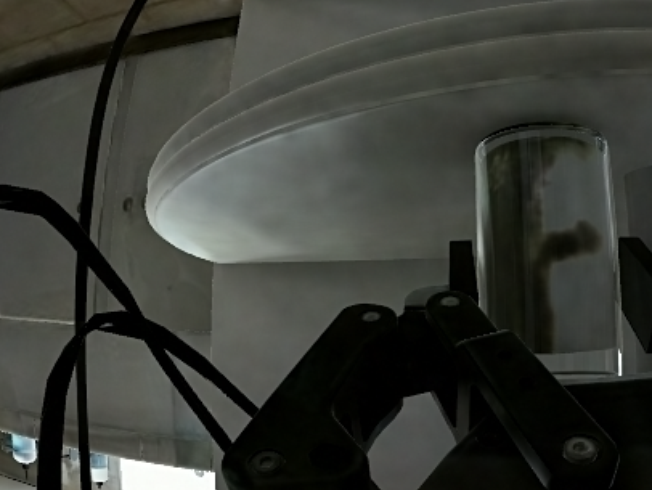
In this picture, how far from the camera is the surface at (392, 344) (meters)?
about 0.119 m
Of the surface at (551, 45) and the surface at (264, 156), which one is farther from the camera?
the surface at (264, 156)
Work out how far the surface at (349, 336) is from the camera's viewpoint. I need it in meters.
about 0.112 m
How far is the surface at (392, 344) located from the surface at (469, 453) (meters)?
about 0.041 m
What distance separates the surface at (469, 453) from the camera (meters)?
about 0.080 m
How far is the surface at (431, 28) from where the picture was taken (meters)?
about 0.124 m
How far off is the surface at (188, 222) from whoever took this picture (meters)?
about 0.285 m
